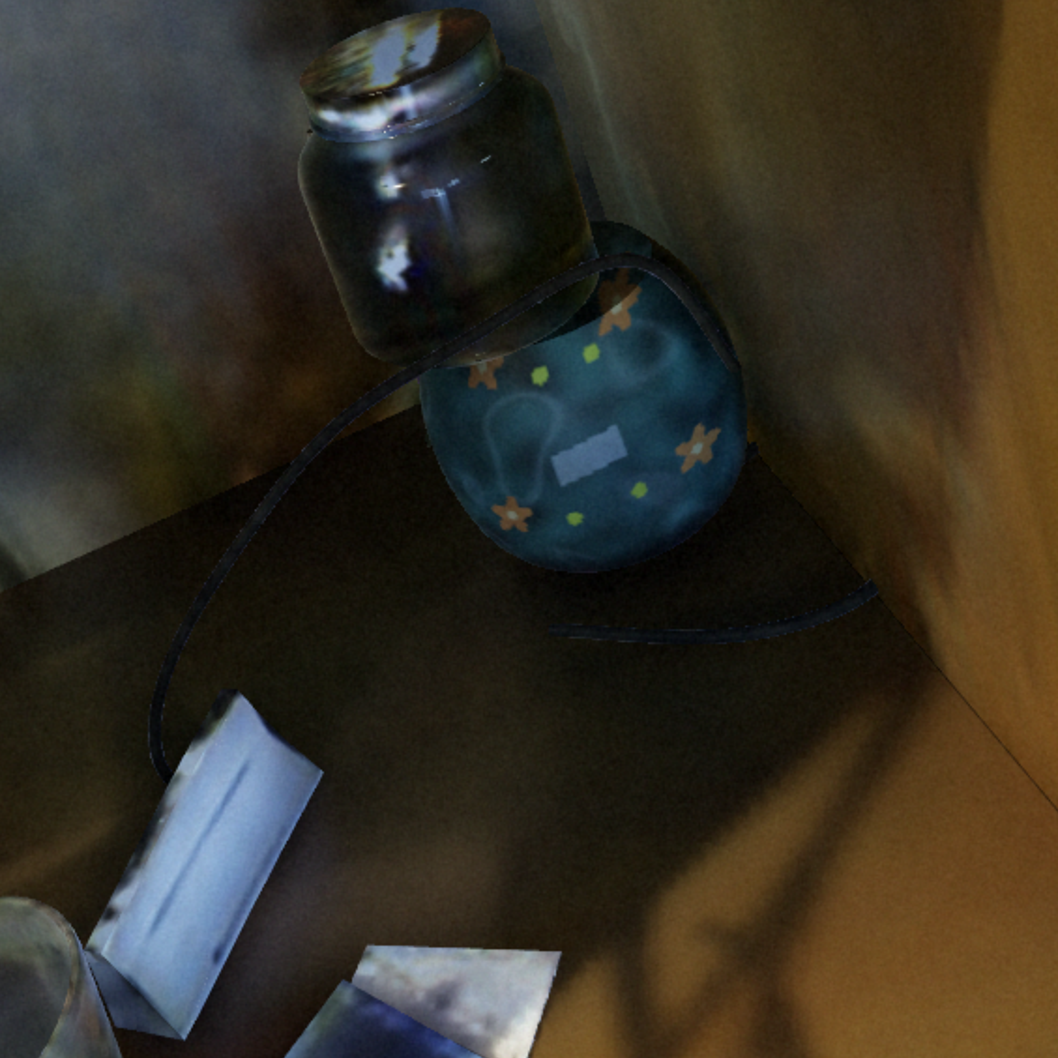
Operator: distance camera the cord at pixel 317,448
Answer in inches.
Robot: around 17.0 in
